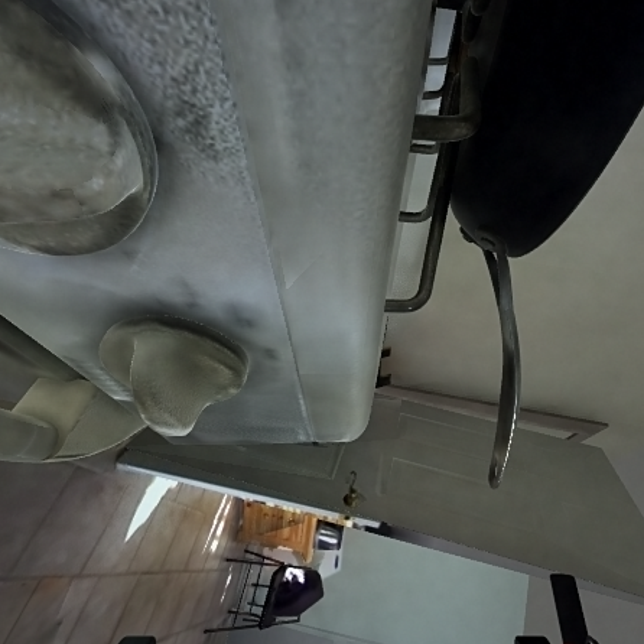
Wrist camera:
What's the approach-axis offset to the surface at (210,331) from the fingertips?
about 2.6 cm
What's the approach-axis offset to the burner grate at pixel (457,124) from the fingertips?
about 1.9 cm
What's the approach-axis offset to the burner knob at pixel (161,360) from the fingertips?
about 1.6 cm
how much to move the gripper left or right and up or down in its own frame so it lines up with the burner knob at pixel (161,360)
left by 6.0 cm / up by 7.3 cm
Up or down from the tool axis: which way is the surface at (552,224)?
up
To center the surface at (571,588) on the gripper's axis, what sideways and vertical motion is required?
right by 23.6 cm / down by 18.4 cm
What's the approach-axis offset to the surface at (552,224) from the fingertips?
about 4.9 cm
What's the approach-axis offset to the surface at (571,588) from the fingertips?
about 28.6 cm
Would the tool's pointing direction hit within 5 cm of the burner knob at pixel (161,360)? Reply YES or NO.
NO
